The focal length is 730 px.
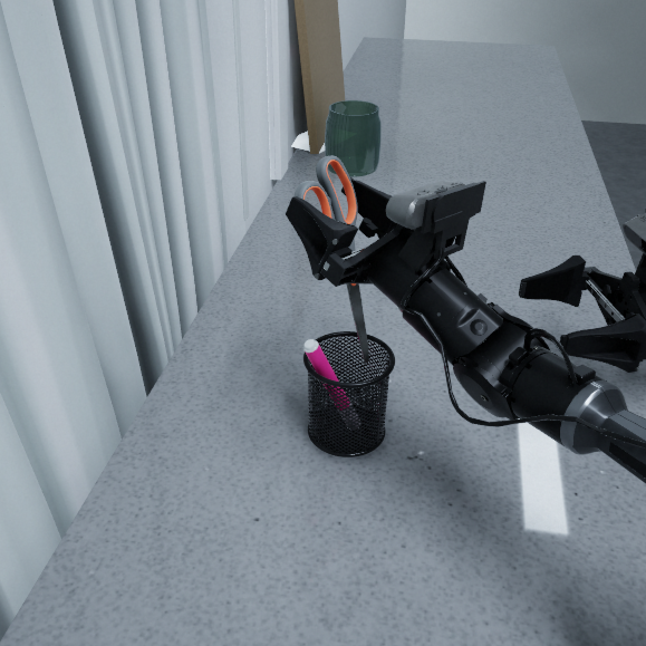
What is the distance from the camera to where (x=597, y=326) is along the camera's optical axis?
3.179 ft

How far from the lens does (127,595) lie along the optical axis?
0.617m

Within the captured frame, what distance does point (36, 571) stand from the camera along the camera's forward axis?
662 millimetres

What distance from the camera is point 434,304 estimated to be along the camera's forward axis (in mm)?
598

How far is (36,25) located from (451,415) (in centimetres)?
56.3

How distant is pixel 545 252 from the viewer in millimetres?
1141

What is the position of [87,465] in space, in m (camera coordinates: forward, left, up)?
(0.743, 0.242, -0.146)

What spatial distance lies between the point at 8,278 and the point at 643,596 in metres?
0.590

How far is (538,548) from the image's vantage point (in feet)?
2.181

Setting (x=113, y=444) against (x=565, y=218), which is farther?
(x=565, y=218)

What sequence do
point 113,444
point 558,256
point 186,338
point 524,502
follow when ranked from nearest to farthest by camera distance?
1. point 524,502
2. point 113,444
3. point 186,338
4. point 558,256

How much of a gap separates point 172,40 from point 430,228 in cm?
51.4

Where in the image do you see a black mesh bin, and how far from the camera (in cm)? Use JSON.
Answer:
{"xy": [340, 444], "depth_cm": 74.9}

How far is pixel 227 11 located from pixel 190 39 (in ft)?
0.503

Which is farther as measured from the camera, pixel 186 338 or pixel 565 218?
pixel 565 218

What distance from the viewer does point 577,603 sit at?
618 millimetres

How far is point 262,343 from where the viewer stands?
0.928m

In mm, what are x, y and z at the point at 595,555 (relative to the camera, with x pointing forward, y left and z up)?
(659, -245, -208)
